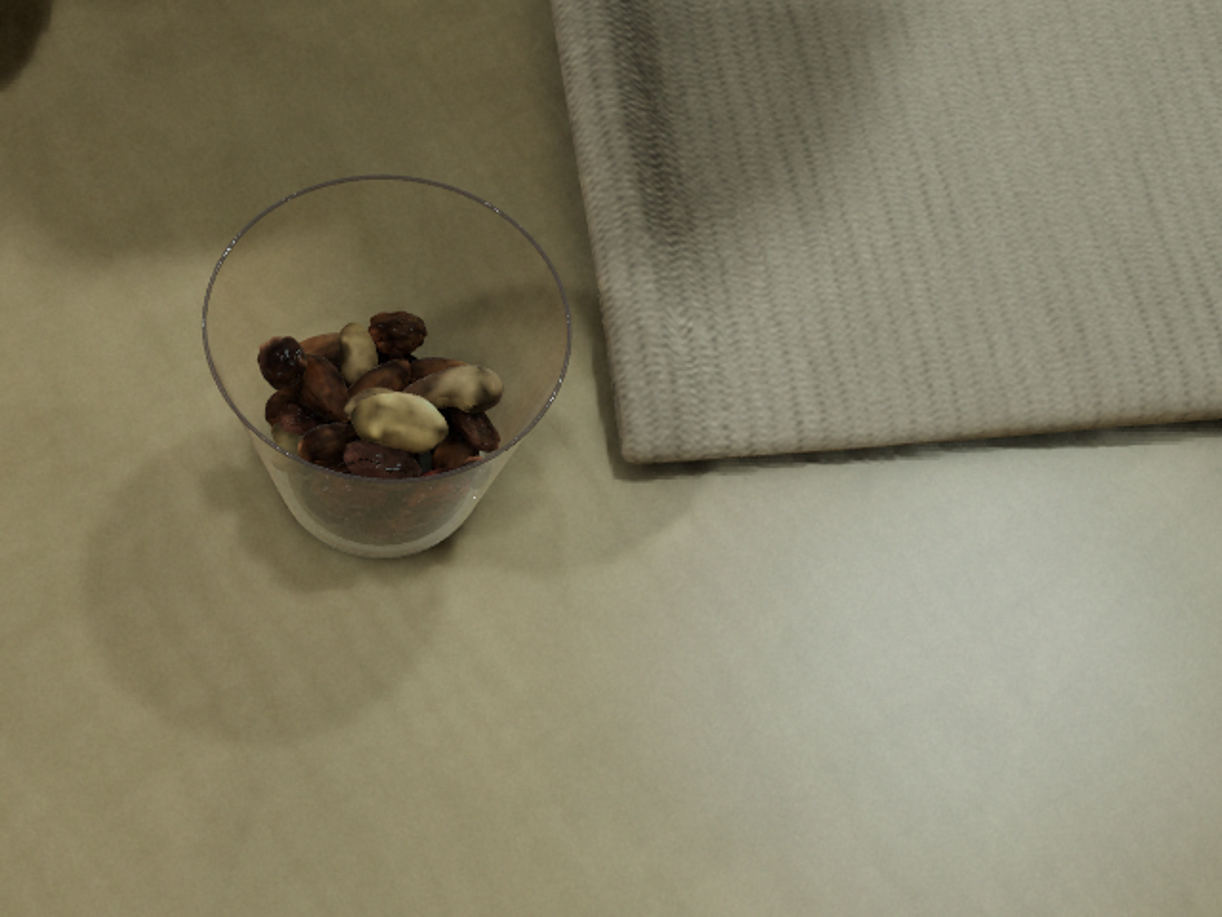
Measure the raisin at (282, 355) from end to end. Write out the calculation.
Actual size: about 1.3 cm
Edges: (282, 336), (282, 387)
Apparent size = 387 - 336 = 51 px
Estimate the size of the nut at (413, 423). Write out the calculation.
Actual size: about 2.5 cm
Edges: (351, 411), (448, 430)
Apparent size = sqrt((448 - 351)^2 + (430 - 411)^2) = 99 px
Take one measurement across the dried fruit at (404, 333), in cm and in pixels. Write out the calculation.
Actual size: about 1.5 cm
Edges: (370, 333), (427, 333)
Apparent size = 427 - 370 = 57 px
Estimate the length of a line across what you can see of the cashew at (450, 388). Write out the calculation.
Actual size: about 2.5 cm
Edges: (404, 388), (503, 388)
Apparent size = 503 - 404 = 99 px
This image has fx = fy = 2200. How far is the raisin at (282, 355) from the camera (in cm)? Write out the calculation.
Depth = focal length * actual size / apparent size = 2200 * 1.3 / 51 = 56.1 cm
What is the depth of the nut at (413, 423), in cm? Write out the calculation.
Depth = focal length * actual size / apparent size = 2200 * 2.5 / 99 = 55.6 cm
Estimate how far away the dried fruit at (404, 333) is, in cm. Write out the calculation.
Depth = focal length * actual size / apparent size = 2200 * 1.5 / 57 = 57.9 cm
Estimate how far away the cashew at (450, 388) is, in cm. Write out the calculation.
Depth = focal length * actual size / apparent size = 2200 * 2.5 / 99 = 55.6 cm
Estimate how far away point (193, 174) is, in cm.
62.1
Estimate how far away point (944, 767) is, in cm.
55.4
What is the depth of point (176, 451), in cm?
57.5
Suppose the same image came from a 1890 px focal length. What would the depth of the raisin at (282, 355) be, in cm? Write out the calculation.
Depth = focal length * actual size / apparent size = 1890 * 1.3 / 51 = 48.2 cm
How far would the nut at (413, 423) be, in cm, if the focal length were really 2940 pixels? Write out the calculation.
Depth = focal length * actual size / apparent size = 2940 * 2.5 / 99 = 74.2 cm
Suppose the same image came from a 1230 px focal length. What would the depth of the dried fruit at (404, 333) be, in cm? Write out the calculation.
Depth = focal length * actual size / apparent size = 1230 * 1.5 / 57 = 32.4 cm
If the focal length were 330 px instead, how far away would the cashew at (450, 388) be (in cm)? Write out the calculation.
Depth = focal length * actual size / apparent size = 330 * 2.5 / 99 = 8.3 cm
